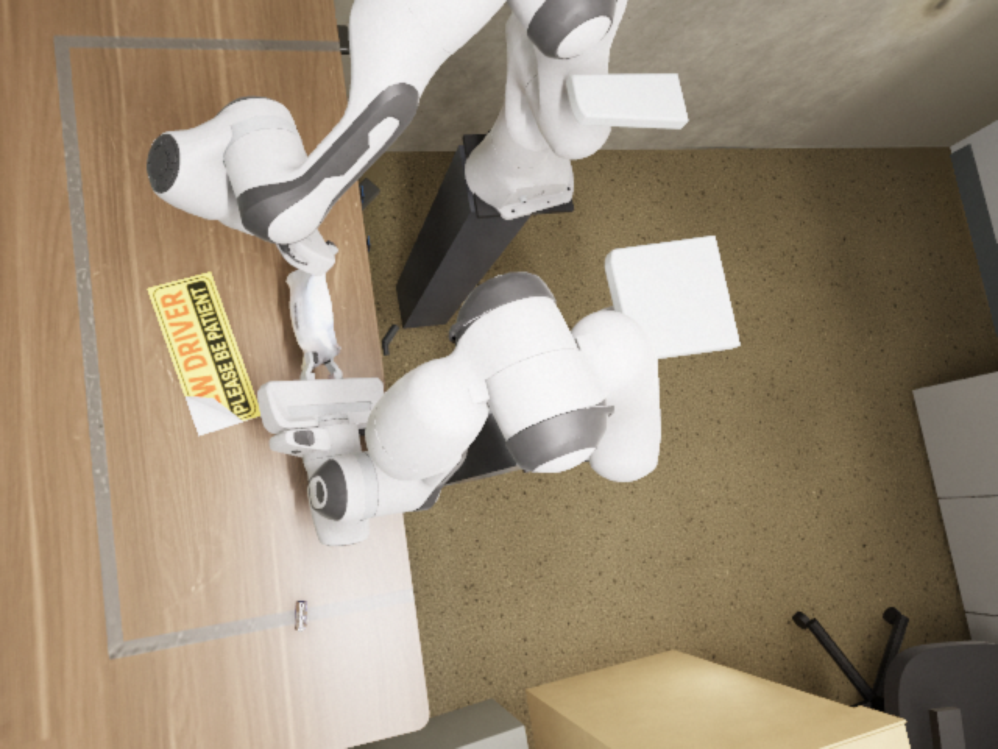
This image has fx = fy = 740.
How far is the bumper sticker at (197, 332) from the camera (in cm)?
128.7
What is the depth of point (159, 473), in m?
1.21
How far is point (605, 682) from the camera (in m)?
2.13
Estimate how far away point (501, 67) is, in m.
2.03
